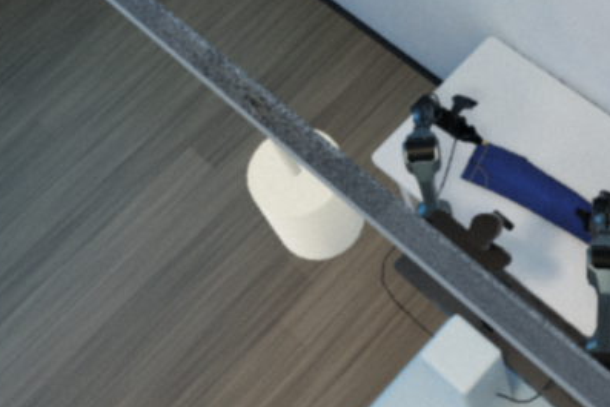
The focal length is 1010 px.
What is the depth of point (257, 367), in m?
3.709
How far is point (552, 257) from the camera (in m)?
2.950
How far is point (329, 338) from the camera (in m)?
3.717
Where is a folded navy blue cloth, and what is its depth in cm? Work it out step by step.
Pixel: (501, 163)
Edge pixels: (527, 208), (545, 173)
Size in pixels = sqrt((545 - 527)**2 + (208 - 173)**2) = 39 px
Actual size ~ 12.6 cm
Depth = focal length * actual size / size in pixels = 1010 * 12.6 / 39 = 326.3 cm
